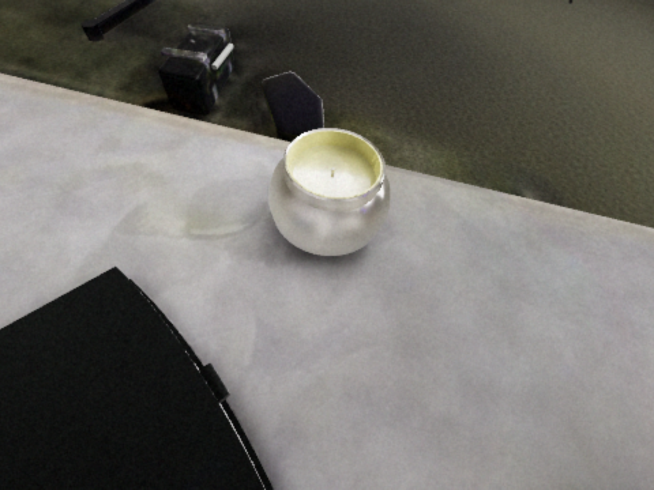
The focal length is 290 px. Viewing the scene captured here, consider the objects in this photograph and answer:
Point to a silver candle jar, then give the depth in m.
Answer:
(314,213), 0.172 m

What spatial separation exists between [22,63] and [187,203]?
1.410 m

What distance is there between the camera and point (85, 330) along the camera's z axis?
14.8 cm

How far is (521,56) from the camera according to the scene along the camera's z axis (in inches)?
54.88

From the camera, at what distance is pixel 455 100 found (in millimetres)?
1145

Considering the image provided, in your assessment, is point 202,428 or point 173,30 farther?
point 173,30

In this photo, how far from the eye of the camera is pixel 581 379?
0.601 ft

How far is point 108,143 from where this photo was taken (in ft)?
0.817

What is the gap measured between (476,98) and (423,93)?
21.9 centimetres

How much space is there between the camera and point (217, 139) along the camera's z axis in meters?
0.264

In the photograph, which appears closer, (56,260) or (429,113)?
(56,260)

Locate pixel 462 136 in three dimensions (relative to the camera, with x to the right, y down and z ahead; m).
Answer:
(0.480, -0.386, 1.026)

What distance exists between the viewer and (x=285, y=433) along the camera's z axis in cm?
15.3

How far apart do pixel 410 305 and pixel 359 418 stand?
7.8 centimetres

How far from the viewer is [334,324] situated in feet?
0.609

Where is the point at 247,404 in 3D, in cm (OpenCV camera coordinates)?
(-4.5, 8.9, 15.8)

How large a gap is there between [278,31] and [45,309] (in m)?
1.534

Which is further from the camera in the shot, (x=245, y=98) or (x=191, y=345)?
(x=245, y=98)
